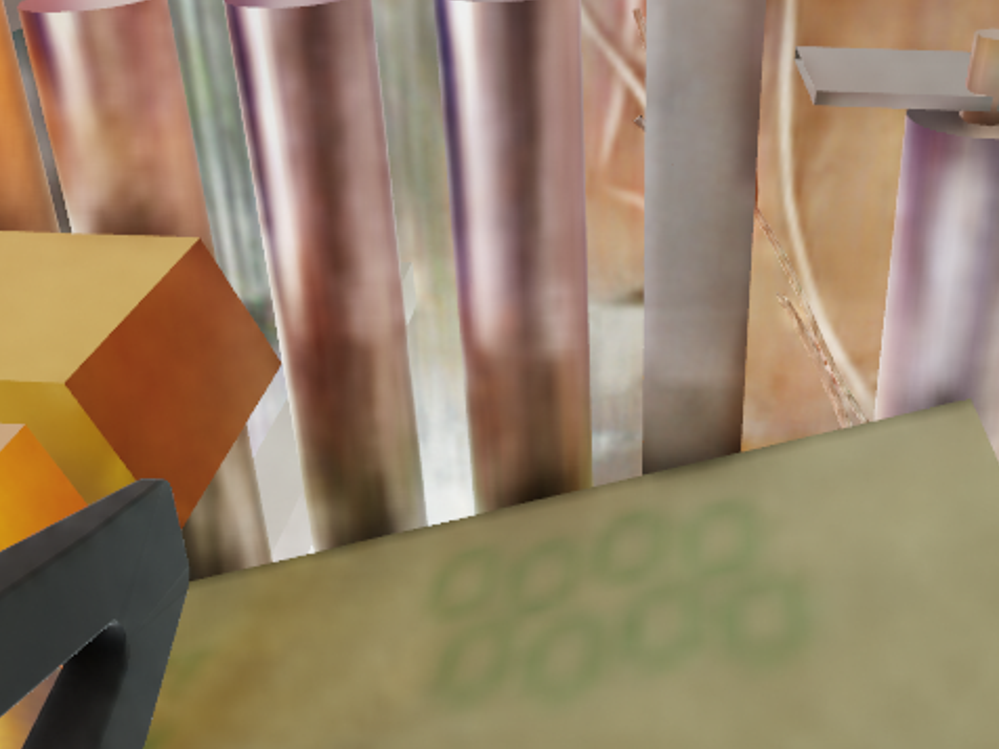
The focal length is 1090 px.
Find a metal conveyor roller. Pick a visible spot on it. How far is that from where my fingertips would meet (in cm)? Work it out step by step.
Where the fingertips would meet: pixel (601, 536), depth ≈ 11.3 cm
Metal conveyor roller: pixel (355, 408), depth ≈ 23.5 cm
Ahead = object depth − fingertip depth = 23.5 − 11.3 = 12.2 cm
Right of the fingertips ≈ -4.4 cm
Down from the fingertips ≈ 0.5 cm
Straight-line distance = √(ahead² + right² + down²) = √(12.2² + (-4.4)² + 0.5²) = 13.0 cm
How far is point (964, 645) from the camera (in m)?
0.159
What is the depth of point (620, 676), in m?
0.179
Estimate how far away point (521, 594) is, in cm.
20.8
